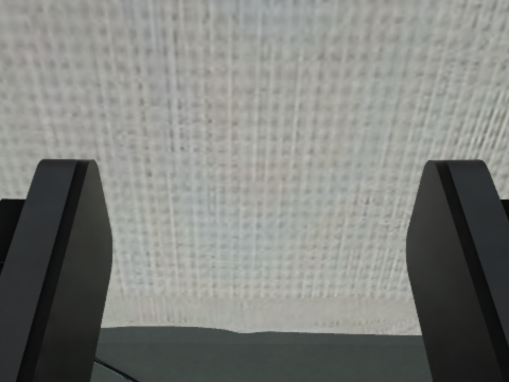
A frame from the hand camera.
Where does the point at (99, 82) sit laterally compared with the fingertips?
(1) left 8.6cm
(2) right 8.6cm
1
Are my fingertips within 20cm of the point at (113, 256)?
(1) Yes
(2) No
2
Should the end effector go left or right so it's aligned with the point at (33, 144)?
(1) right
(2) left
2
